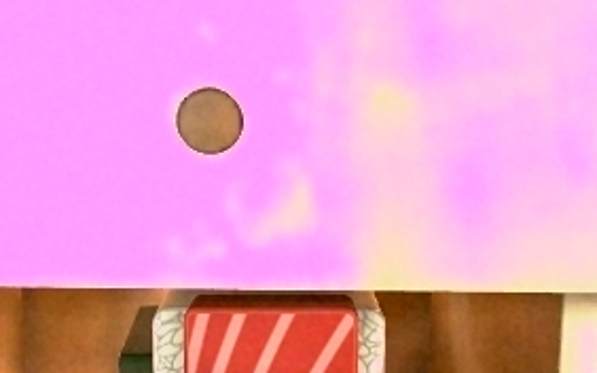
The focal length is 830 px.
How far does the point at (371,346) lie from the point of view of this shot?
13 cm

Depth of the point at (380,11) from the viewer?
11 cm

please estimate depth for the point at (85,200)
11 cm

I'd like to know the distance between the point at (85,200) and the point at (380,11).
4 cm

